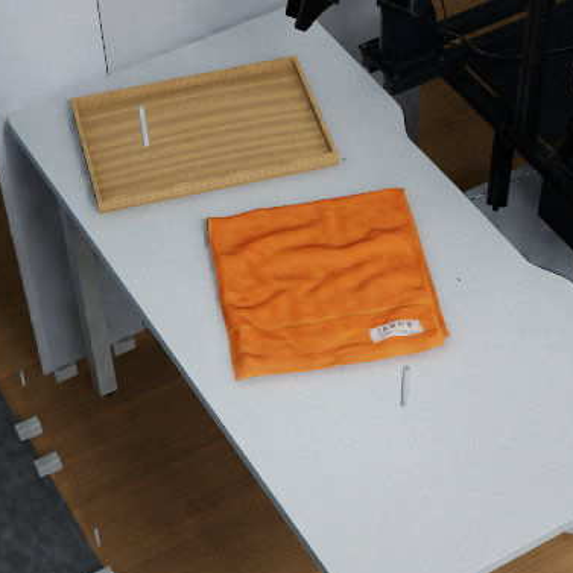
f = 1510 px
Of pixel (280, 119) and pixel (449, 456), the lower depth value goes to pixel (449, 456).
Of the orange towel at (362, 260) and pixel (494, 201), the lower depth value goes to the orange towel at (362, 260).
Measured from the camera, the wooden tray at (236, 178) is 8.3ft away.
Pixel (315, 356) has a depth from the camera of 7.4ft.
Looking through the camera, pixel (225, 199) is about 8.2ft away.
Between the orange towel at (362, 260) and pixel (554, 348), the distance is 1.1ft.
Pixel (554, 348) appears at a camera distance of 7.5ft.
